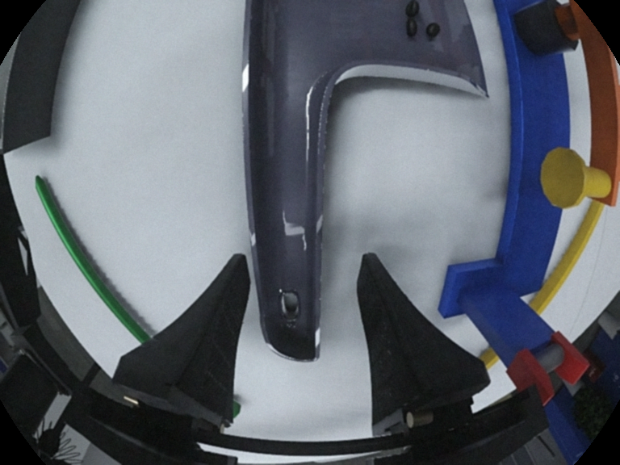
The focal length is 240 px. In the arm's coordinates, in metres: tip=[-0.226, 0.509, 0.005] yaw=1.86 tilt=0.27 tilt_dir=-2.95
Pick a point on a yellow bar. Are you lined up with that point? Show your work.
Yellow bar: at (574, 249)
Where the gripper would land: (304, 262)
Offset right in the image: about 0.236 m
Offset up in the image: about -0.002 m
Image right, in the arm's axes = (cos(yaw), sin(yaw)) = (cos(1.86), sin(1.86)) = (-0.285, 0.958)
Image up, in the arm's axes = (-sin(yaw), cos(yaw)) = (-0.958, -0.285)
Move = offset right * image right + offset up * image up = 0.236 * (-0.285, 0.958) + (-0.002) * (-0.958, -0.285) = (-0.065, 0.227) m
New position = tip + move = (-0.226, 0.509) + (-0.065, 0.227) = (-0.291, 0.736) m
Length of the move = sqrt((-0.065)^2 + 0.227^2) = 0.236 m
Lined up (within 0.02 m)? 0.236 >= 0.02, so no
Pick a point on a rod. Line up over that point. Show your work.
Rod: at (42, 188)
Where the gripper would land: (304, 262)
Offset right in the image: about -0.186 m
Offset up in the image: about 0.049 m
Image right, in the arm's axes = (cos(yaw), sin(yaw)) = (cos(1.86), sin(1.86)) = (-0.285, 0.958)
Image up, in the arm's axes = (-sin(yaw), cos(yaw)) = (-0.958, -0.285)
Move = offset right * image right + offset up * image up = -0.186 * (-0.285, 0.958) + 0.049 * (-0.958, -0.285) = (0.006, -0.192) m
New position = tip + move = (-0.226, 0.509) + (0.006, -0.192) = (-0.220, 0.317) m
Length of the move = sqrt(0.006^2 + (-0.192)^2) = 0.192 m
Lined up before the move (within 0.02 m)? 0.192 >= 0.02, so no
